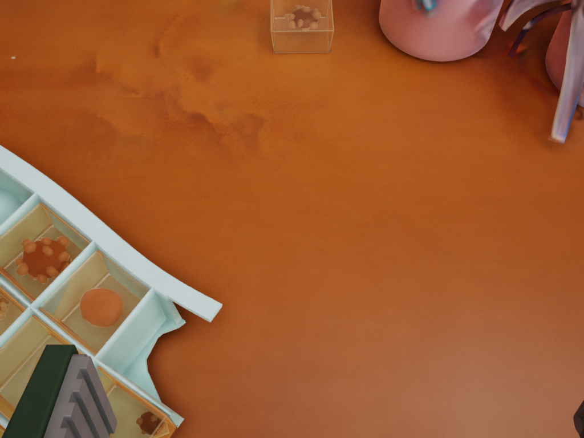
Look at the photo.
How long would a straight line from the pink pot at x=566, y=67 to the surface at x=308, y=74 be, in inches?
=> 5in
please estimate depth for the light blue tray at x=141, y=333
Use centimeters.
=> 20cm
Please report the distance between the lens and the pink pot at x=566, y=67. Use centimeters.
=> 24cm
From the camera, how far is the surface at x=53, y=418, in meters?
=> 0.08m
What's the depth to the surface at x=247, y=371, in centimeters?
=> 21cm
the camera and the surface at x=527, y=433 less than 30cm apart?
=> yes
